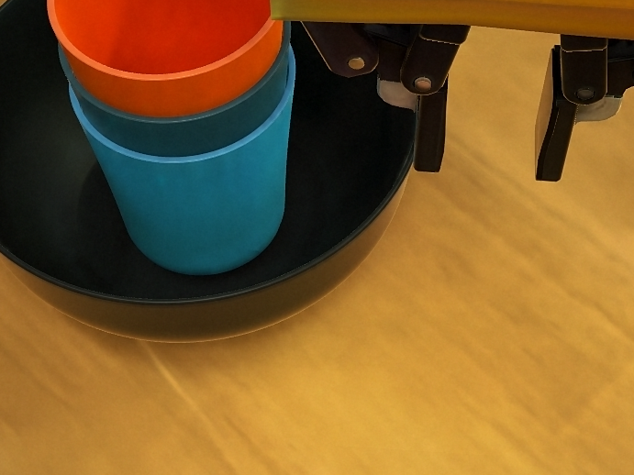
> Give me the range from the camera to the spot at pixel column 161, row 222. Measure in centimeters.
It's roughly 64.7 cm from the lens.
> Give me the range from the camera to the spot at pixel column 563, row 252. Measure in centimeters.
It's roughly 68.5 cm from the lens.
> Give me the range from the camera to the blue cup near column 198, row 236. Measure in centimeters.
It's roughly 65.2 cm from the lens.
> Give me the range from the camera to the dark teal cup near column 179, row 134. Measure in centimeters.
It's roughly 59.8 cm from the lens.
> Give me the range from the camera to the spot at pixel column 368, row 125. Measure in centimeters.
It's roughly 69.7 cm from the lens.
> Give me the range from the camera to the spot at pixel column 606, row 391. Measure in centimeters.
It's roughly 65.0 cm from the lens.
